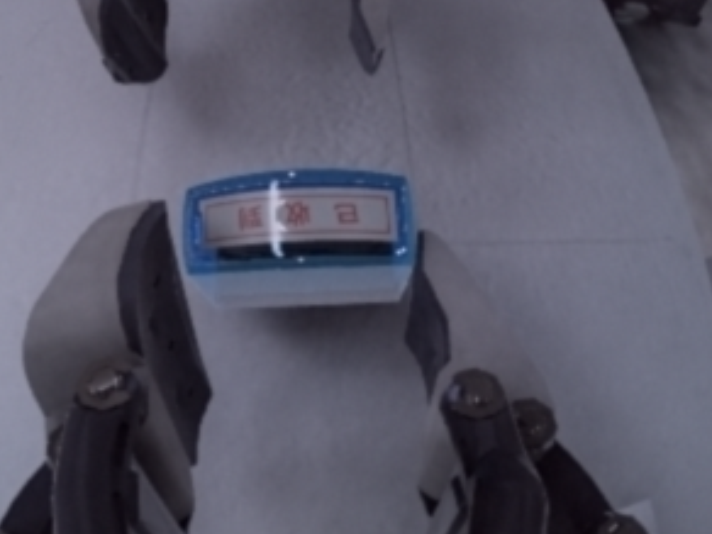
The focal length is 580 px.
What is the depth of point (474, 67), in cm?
20.6
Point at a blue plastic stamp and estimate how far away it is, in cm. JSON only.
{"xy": [237, 262], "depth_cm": 10.7}
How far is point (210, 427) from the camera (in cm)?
15.4
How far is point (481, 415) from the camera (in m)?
0.078
